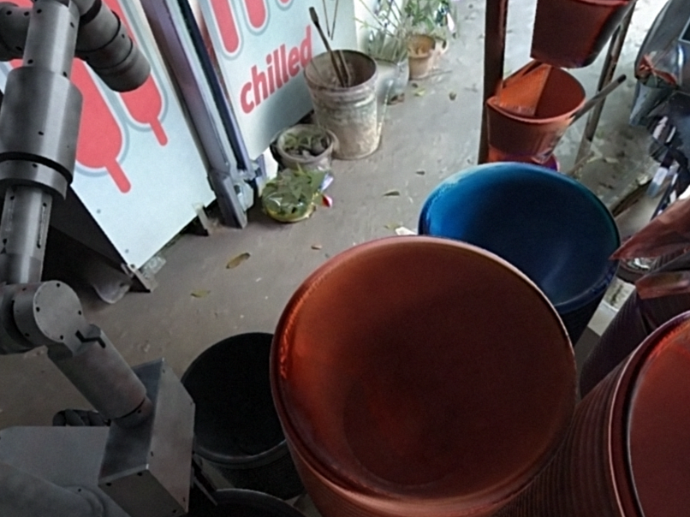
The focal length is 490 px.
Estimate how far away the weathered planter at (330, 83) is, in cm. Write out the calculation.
True span ~ 28.4 cm
Opposite edges: (306, 83), (376, 85)
Span in pixels = sqrt((376 - 306)**2 + (85 - 83)**2) = 70 px
Depth = focal length * true span / span in pixels = 490 * 28.4 / 70 = 198.8 cm
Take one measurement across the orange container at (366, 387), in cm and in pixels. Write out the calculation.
True span ~ 29.6 cm
Opposite edges: (269, 376), (576, 376)
Span in pixels = 576 - 269 = 307 px
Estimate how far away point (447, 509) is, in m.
0.404
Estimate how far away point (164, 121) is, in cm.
160.4
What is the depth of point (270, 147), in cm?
206.9
